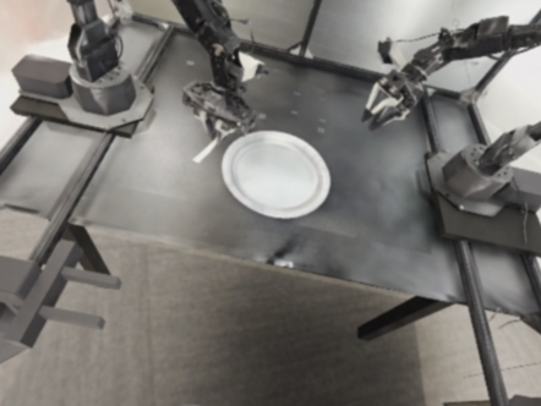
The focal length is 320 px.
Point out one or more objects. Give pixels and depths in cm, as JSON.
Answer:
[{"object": "white plate", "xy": [264, 171], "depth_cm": 78.7}]

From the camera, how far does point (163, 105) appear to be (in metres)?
0.844

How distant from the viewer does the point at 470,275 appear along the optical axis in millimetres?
722

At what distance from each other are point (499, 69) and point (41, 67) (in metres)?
1.276

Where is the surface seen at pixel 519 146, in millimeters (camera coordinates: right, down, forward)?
(521, -119, 703)

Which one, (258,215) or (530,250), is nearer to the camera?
(258,215)

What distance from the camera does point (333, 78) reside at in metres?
1.073

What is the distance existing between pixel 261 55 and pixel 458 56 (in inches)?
23.19

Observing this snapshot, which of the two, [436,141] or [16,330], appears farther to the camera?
[436,141]

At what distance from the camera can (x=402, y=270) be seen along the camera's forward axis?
710 millimetres

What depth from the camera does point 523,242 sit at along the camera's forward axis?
2.568ft

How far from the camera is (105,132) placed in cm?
72.9

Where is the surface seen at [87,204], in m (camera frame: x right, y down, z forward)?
(-0.376, 0.004, 0.640)

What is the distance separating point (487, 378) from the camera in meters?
0.607

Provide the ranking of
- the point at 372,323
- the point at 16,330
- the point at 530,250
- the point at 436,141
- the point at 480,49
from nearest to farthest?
1. the point at 16,330
2. the point at 480,49
3. the point at 530,250
4. the point at 436,141
5. the point at 372,323

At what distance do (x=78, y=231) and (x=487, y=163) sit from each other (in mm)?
1076

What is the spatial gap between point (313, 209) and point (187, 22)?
0.441 metres

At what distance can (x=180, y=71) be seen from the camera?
93.7 centimetres
